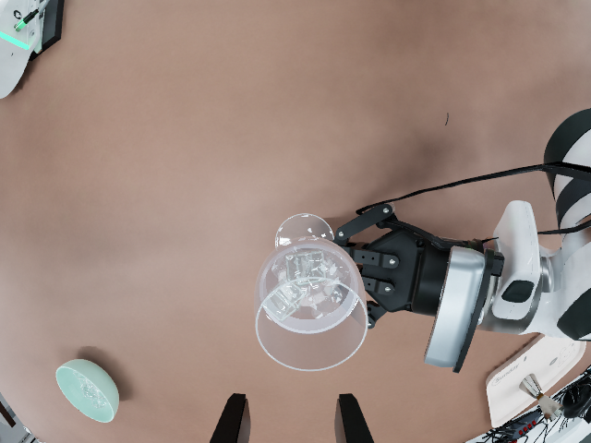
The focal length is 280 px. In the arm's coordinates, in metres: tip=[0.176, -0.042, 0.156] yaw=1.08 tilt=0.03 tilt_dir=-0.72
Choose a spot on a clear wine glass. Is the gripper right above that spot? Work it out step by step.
Clear wine glass: at (334, 302)
Going straight down, the gripper lands at: (294, 310)
Gap right in the image ≈ 0.029 m
Gap up in the image ≈ 0.007 m
Image right, in the arm's axes = (cos(yaw), sin(yaw)) = (cos(1.08), sin(1.08)) = (0.471, 0.882)
Image up, in the arm's axes = (-sin(yaw), cos(yaw)) = (-0.882, 0.471)
Move = gap right × image right + gap up × image up = 0.029 × (0.471, 0.882) + 0.007 × (-0.882, 0.471) = (0.007, 0.029) m
New position = tip + move = (0.176, -0.042) + (0.007, 0.029) = (0.183, -0.013) m
Length of the move = √(0.007² + 0.029²) = 0.030 m
Lined up (within 0.02 m)? 0.030 ≥ 0.02, so no
